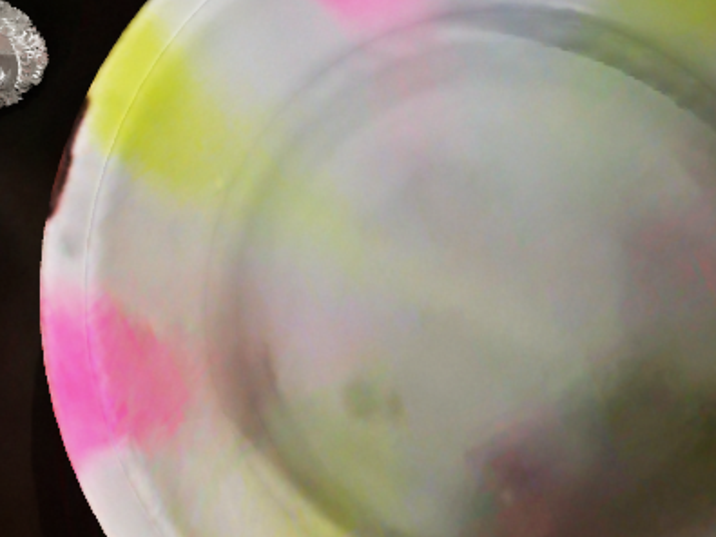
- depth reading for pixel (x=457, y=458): 72.1cm.
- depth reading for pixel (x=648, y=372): 71.8cm.
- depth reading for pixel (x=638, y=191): 72.5cm.
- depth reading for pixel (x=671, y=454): 71.4cm.
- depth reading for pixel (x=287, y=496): 72.1cm.
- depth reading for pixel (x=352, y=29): 72.1cm.
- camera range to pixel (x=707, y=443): 71.3cm.
